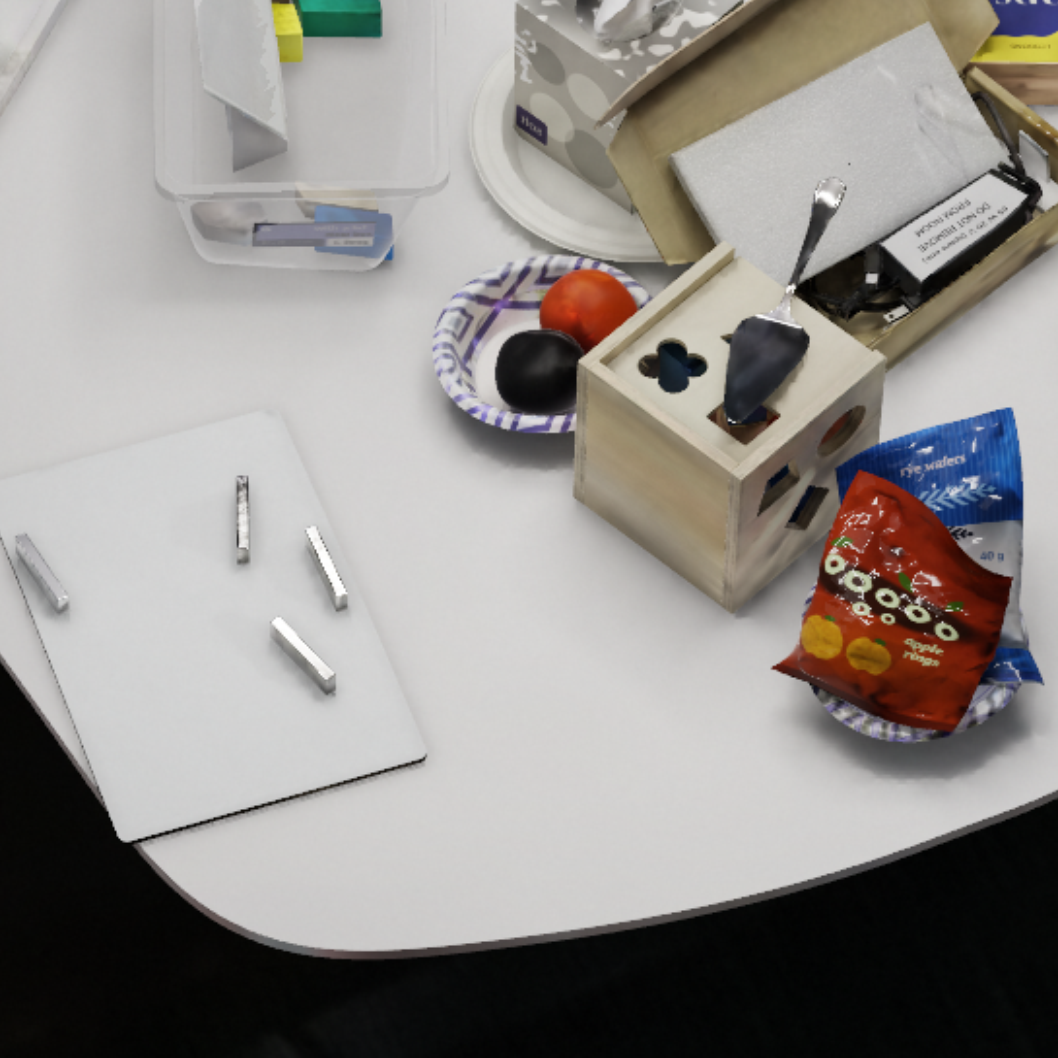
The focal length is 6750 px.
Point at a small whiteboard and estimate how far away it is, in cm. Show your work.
Pixel: (156, 585)
Edges: (56, 680), (347, 566)
Size in pixels = sqrt((347 - 56)^2 + (680 - 566)^2) = 313 px
Actual size: about 20.4 cm
Distance = focal length * actual size / size in pixels = 6750 * 20.4 / 313 = 439.9 cm
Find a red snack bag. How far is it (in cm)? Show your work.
Pixel: (901, 593)
Edges: (862, 710), (942, 522)
Size in pixels = sqrt((942 - 862)^2 + (710 - 522)^2) = 204 px
Actual size: about 12.9 cm
Distance = focal length * actual size / size in pixels = 6750 * 12.9 / 204 = 426.8 cm
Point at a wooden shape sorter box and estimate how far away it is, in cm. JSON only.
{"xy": [703, 501], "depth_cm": 429.5}
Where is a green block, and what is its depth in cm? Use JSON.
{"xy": [344, 4], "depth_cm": 461.9}
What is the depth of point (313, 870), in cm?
421.9
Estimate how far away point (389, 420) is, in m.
4.440
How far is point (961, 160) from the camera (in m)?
4.553
